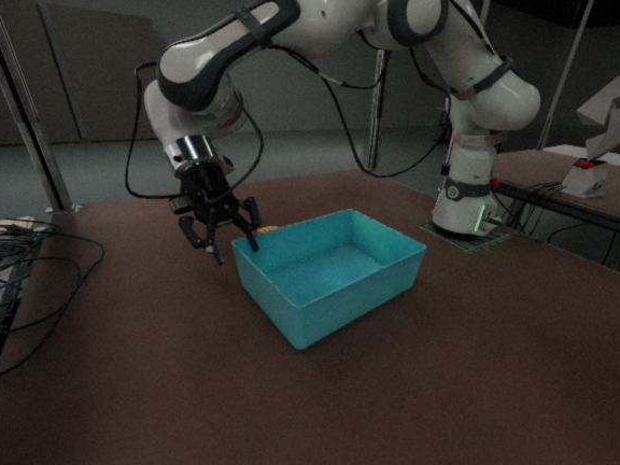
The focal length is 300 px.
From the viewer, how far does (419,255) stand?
1.891 feet

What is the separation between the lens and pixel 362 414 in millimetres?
392

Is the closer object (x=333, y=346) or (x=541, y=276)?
(x=333, y=346)

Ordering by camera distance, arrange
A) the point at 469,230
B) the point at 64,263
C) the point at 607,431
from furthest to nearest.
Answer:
the point at 469,230 → the point at 64,263 → the point at 607,431

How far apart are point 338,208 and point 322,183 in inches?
10.72

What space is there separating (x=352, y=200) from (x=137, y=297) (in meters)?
0.731

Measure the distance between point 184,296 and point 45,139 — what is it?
0.639 m

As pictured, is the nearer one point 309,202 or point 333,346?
point 333,346

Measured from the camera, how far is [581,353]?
0.469 metres

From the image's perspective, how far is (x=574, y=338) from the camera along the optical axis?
0.498 m

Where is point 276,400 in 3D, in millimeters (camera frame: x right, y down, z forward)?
(-43, 230, 414)

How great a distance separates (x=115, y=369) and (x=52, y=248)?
466mm

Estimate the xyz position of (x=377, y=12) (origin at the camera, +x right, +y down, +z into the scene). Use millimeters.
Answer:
(130, -413, 549)

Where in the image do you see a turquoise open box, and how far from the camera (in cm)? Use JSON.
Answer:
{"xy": [316, 301], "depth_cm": 44.4}

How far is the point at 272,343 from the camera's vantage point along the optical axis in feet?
1.646

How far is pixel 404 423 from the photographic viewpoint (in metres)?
0.379

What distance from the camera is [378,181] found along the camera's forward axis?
51.76 inches

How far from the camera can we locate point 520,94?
23.53 inches
